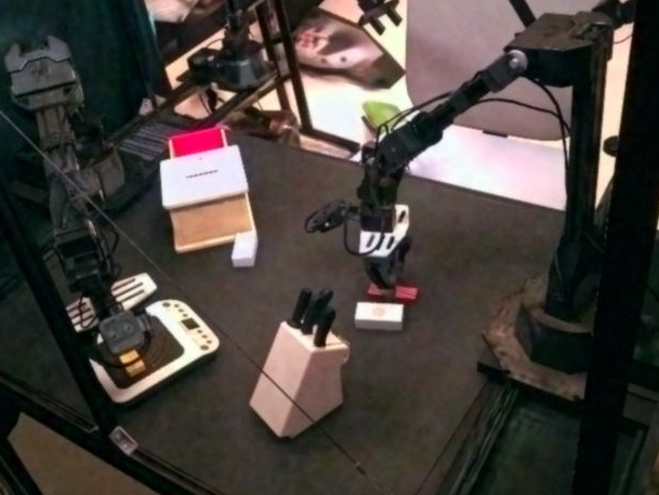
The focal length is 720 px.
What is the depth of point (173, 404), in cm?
104.7
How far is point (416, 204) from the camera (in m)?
1.327
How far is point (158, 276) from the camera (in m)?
1.274
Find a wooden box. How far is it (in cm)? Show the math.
Position in the image: (218, 205)
Edges: (162, 198), (246, 179)
Size in pixels = √((246 − 162)² + (198 − 179)²) = 86 px
Physical size ≈ 15.1 cm
Distance from the camera = focal length × physical size ÷ size in pixels = 720 × 15.1 ÷ 86 = 126.4 cm
